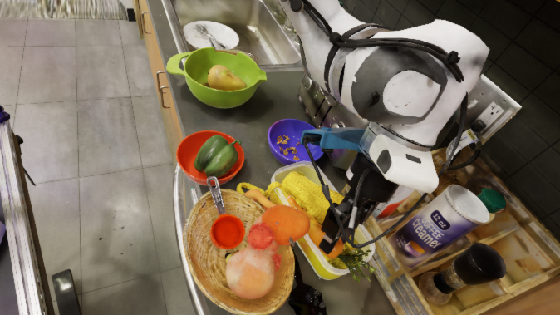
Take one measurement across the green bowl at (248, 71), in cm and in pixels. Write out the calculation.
Actual size: about 19.6 cm
Opposite edges: (193, 50), (248, 99)
Size in the image = sqrt((248 - 193)^2 + (99 - 50)^2) = 74 px
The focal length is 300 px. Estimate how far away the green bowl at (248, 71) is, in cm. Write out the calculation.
Depth = focal length * actual size / size in the image = 300 * 19.6 / 74 = 79.5 cm
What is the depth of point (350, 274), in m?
0.582
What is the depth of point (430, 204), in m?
0.524
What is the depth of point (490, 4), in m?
0.621
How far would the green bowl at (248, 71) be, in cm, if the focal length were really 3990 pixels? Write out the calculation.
Depth = focal length * actual size / size in the image = 3990 * 19.6 / 74 = 1056.8 cm
